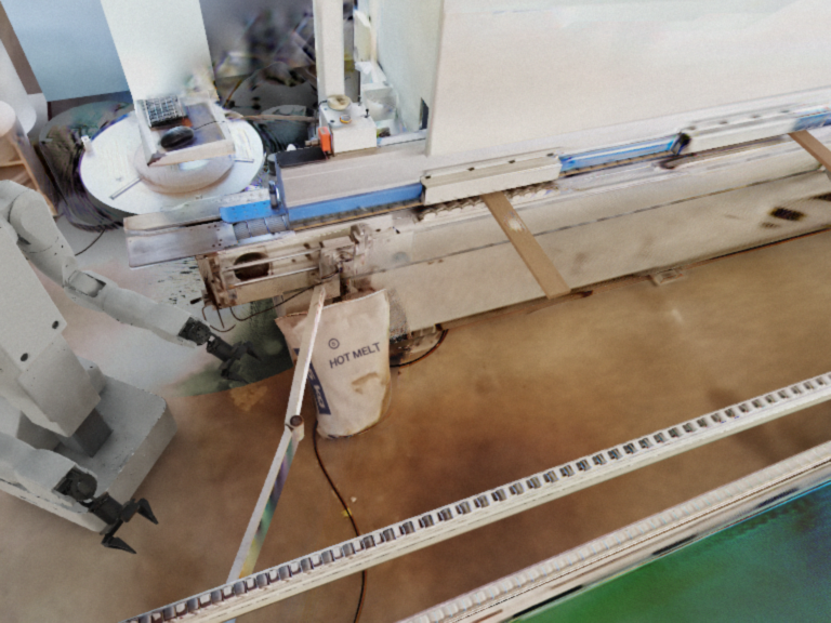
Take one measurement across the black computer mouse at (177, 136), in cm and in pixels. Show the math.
Real size ≈ 10.5 cm
Edges: (160, 142), (193, 131)
Size in pixels = √((193 − 160)² + (142 − 131)²) = 35 px
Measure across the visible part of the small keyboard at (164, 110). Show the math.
Real size ≈ 9.9 cm
Edges: (148, 113), (180, 108)
Size in pixels = √((180 − 148)² + (113 − 108)²) = 32 px
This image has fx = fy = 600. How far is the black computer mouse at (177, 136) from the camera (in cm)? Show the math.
Depth = focal length × real size ÷ size in pixels = 600 × 10.5 ÷ 35 = 180.0 cm
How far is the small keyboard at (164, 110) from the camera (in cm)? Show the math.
Depth = focal length × real size ÷ size in pixels = 600 × 9.9 ÷ 32 = 185.6 cm
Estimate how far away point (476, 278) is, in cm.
267.5
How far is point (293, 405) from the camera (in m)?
1.89
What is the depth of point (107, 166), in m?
2.26
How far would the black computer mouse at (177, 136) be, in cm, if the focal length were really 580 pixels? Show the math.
Depth = focal length × real size ÷ size in pixels = 580 × 10.5 ÷ 35 = 174.0 cm
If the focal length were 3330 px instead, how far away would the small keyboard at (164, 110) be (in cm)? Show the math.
Depth = focal length × real size ÷ size in pixels = 3330 × 9.9 ÷ 32 = 1030.2 cm
